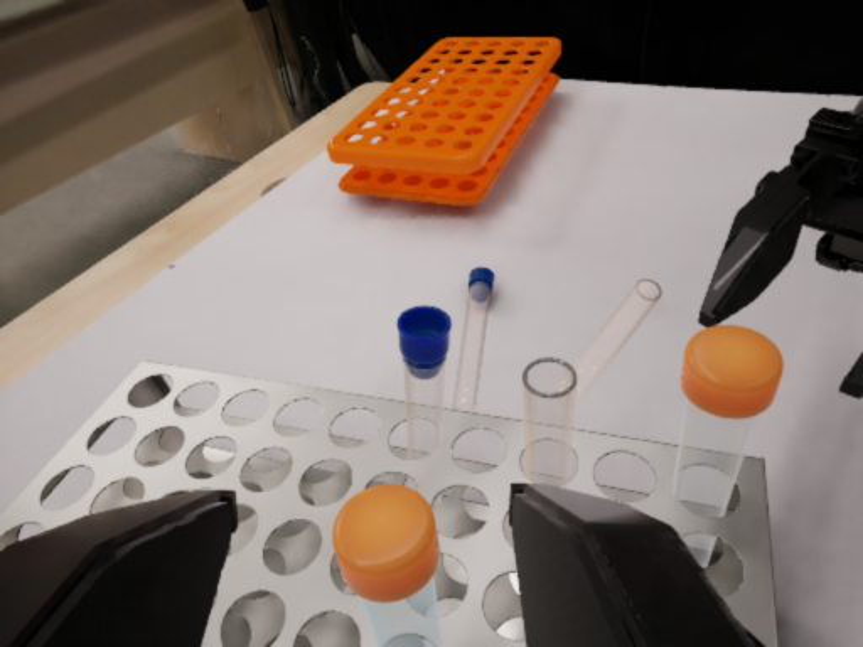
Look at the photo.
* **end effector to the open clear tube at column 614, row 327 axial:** 0.238 m
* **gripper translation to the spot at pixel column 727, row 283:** 0.093 m right, 0.008 m up, 0.104 m forward
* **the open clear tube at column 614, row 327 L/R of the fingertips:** right
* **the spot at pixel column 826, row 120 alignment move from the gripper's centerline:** 0.136 m right, 0.056 m up
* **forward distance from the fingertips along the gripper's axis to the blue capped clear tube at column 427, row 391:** 0.107 m
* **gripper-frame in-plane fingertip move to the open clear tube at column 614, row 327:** 0.103 m right, 0.042 m down
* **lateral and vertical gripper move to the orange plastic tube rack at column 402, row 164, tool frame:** 0.015 m left, 0.041 m up
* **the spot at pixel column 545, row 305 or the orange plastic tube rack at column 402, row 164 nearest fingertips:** the spot at pixel column 545, row 305
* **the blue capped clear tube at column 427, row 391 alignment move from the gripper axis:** 0.005 m right, 0.026 m down
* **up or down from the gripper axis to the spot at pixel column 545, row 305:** down
